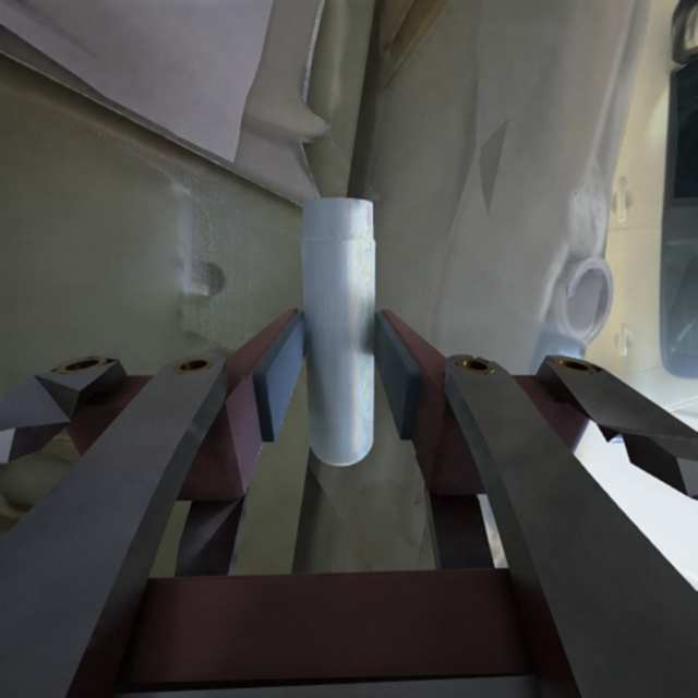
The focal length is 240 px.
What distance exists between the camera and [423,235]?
0.613 ft

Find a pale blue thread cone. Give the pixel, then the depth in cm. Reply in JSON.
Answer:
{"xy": [332, 374], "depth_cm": 10.3}

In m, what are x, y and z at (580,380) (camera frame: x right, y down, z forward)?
(0.038, 0.005, 0.039)

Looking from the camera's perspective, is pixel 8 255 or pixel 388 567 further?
pixel 388 567

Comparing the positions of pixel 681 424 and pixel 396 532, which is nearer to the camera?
pixel 681 424

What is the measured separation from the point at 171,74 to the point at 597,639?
0.239 m

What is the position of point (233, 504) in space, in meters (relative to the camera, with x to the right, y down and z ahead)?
(-0.022, 0.030, 0.047)

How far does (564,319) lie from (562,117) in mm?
113

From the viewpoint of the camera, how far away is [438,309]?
0.442ft

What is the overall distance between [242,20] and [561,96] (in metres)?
0.196

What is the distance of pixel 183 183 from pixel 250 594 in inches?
8.84

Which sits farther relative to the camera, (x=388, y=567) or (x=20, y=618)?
(x=388, y=567)

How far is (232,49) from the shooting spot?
5.91 inches

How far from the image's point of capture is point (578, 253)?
144mm

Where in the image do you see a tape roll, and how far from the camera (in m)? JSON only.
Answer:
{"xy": [597, 262], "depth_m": 0.137}

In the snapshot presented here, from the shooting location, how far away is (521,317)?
12.4 cm

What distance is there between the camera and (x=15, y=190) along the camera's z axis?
0.130 metres

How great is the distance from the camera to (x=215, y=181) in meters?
0.173

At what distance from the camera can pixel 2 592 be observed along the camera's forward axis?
1.4 cm
